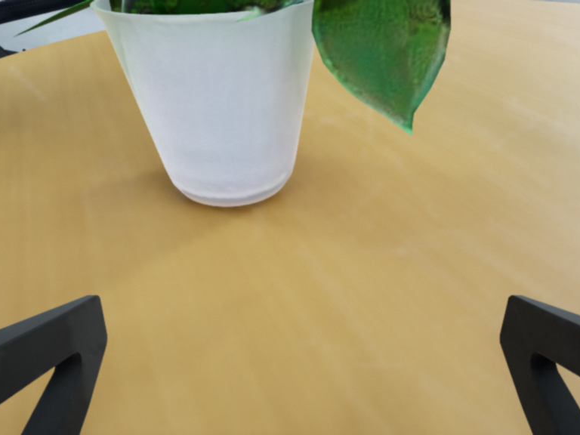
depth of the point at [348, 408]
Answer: approx. 16.6 centimetres
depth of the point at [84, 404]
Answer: approx. 10.8 centimetres
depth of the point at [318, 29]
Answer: approx. 19.6 centimetres
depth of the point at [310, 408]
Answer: approx. 16.6 centimetres
